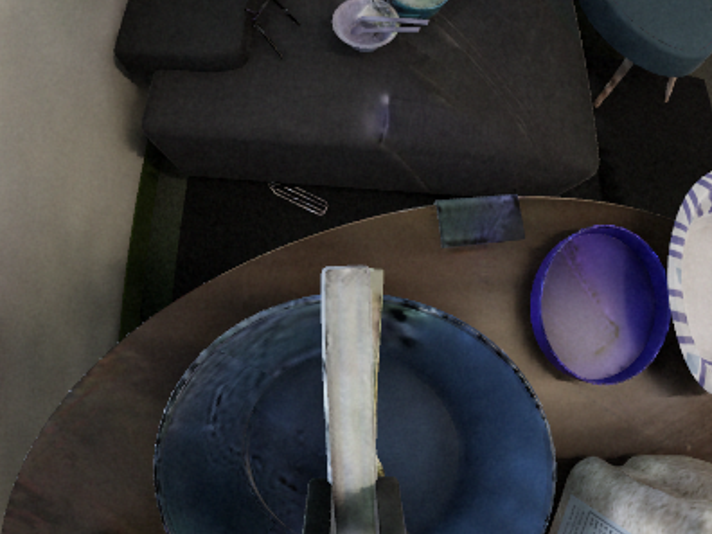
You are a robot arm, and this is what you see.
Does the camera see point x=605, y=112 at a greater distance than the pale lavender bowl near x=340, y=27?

Yes.

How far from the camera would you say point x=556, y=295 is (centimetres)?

24.9cm.

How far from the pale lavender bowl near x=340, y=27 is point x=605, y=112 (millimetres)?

1041mm.

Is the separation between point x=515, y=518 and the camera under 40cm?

Yes.

